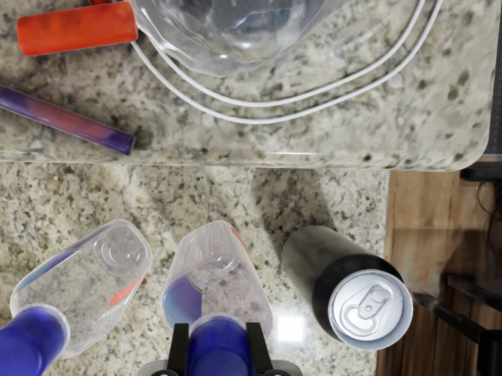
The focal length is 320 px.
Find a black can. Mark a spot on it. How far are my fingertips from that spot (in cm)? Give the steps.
Where the fingertips would meet: pixel (219, 342), depth ≈ 16.2 cm
Black can: pixel (355, 283), depth ≈ 20.9 cm
Forward = object depth − fingertip depth = 20.9 − 16.2 = 4.7 cm
Right of the fingertips ≈ 9.1 cm
Down from the fingertips ≈ -1.6 cm
Straight-line distance = √(forward² + right² + down²) = √(4.7² + 9.1² + (-1.6)²) = 10.4 cm
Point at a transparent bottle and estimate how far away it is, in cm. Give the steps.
Location: (216, 263)
Opposite edges: (166, 277), (260, 281)
Apparent size = √((260 − 166)² + (281 − 277)²) = 94 px
Actual size ≈ 6.0 cm
Depth = focal length × actual size ÷ apparent size = 320 × 6.0 ÷ 94 = 20.4 cm
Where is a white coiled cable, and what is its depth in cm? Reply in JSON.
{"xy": [402, 66], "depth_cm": 19.6}
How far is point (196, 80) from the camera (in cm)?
20.1
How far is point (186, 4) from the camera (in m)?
0.174
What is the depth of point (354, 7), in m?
0.196
